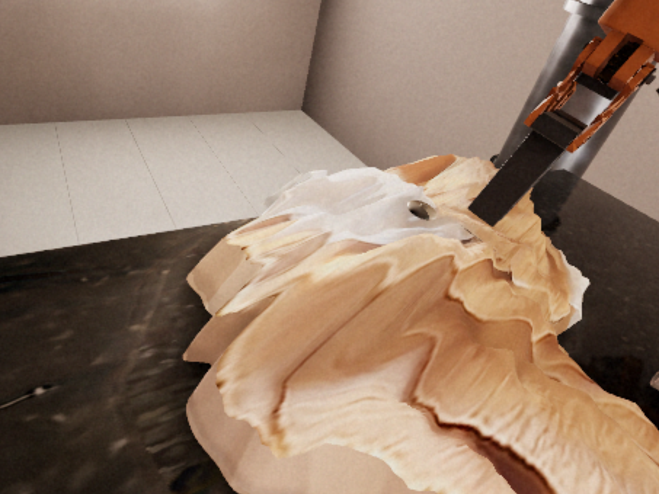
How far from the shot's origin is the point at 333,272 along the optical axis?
0.902ft

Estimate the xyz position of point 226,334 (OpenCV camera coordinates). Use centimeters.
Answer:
(-6.6, 5.5, 26.2)

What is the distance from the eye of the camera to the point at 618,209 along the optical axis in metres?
0.578

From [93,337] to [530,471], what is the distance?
0.249 meters

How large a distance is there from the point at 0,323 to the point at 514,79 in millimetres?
2218

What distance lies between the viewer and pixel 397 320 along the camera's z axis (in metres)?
0.276

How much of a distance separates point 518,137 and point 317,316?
2.191ft

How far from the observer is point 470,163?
1.464ft

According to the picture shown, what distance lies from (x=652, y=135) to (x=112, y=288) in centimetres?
192.7

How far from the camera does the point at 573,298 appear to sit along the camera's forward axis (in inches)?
14.34

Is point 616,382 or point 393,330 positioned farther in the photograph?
point 616,382

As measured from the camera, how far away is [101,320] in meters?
0.273

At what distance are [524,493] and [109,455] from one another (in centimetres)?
19.6

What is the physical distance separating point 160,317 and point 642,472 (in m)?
0.275

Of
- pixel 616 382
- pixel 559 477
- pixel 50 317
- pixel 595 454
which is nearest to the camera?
pixel 559 477

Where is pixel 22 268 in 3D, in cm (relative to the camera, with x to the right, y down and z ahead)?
(-22.7, 1.6, 29.0)

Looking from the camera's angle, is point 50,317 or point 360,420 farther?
point 50,317

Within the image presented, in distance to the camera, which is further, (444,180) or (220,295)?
(444,180)

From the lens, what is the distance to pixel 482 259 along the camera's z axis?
313 millimetres

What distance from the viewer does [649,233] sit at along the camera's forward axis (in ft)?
1.786

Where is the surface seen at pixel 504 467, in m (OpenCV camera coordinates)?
(0.076, 0.099, 0.209)

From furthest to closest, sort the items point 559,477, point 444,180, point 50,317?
point 444,180
point 50,317
point 559,477

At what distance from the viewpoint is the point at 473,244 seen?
32.7 centimetres
